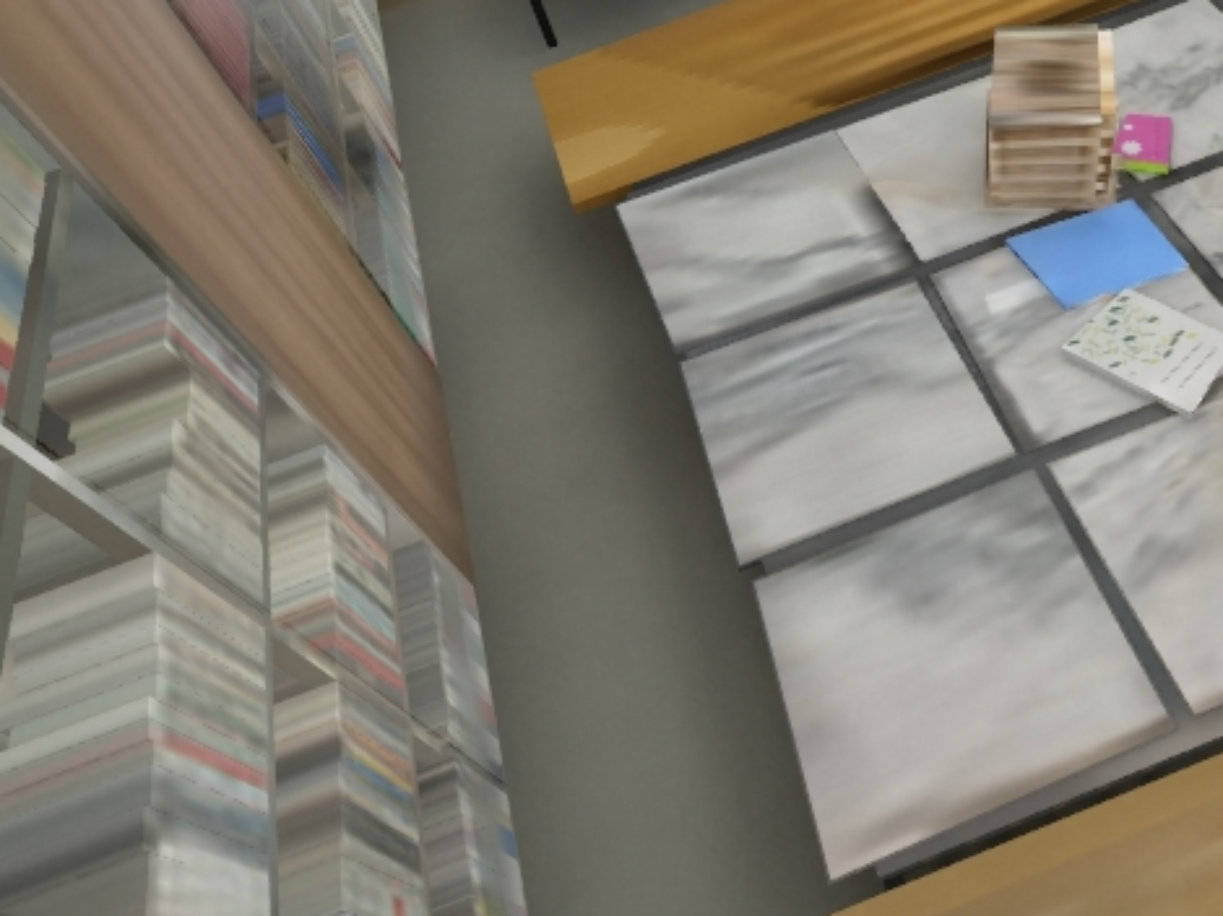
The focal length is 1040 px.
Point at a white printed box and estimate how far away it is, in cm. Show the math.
Position in the image: (1180, 370)
Edge pixels: (1093, 318), (1214, 379)
Size in pixels = sqrt((1214 - 1093)^2 + (379 - 318)^2) = 136 px
Real size: about 28.0 cm
Distance = focal length * real size / size in pixels = 1040 * 28.0 / 136 = 214.1 cm
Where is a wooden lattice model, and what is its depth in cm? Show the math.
Position in the image: (1039, 105)
Edge pixels: (1051, 26), (1051, 207)
Size in pixels = 207 - 26 = 181 px
Real size: about 44.0 cm
Distance = focal length * real size / size in pixels = 1040 * 44.0 / 181 = 252.8 cm
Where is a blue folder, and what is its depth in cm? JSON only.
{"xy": [1091, 264], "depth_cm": 240.9}
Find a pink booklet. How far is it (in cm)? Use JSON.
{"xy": [1138, 139], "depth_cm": 263.0}
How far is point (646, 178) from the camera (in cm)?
294.4
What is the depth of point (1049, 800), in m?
1.764
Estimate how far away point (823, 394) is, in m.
2.340
